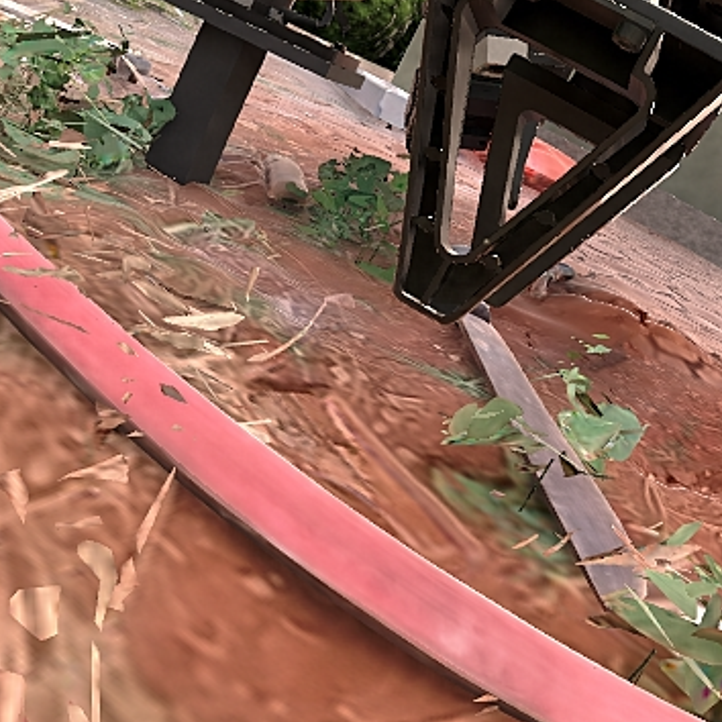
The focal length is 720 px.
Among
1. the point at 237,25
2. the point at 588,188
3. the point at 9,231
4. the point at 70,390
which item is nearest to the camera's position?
the point at 588,188

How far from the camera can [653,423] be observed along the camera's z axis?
0.480m

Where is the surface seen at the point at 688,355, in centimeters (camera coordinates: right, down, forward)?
(31.2, 0.2, 64.1)

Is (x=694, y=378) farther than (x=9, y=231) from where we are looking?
Yes

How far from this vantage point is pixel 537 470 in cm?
33.2

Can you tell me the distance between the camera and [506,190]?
21.2 centimetres

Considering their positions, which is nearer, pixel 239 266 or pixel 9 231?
pixel 9 231

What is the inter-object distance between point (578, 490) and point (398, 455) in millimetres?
95

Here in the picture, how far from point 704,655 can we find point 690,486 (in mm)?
252

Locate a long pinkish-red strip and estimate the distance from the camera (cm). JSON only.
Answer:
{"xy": [243, 478], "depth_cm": 21.8}

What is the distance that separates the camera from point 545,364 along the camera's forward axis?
1.704ft

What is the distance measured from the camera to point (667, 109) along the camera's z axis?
0.403ft

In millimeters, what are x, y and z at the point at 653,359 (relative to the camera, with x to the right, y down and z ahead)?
(262, 4, 611)

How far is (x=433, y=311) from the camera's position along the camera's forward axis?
142mm

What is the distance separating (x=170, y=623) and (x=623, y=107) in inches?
7.54

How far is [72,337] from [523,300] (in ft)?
1.664

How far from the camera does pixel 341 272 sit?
20.94 inches

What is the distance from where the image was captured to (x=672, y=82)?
0.399 ft
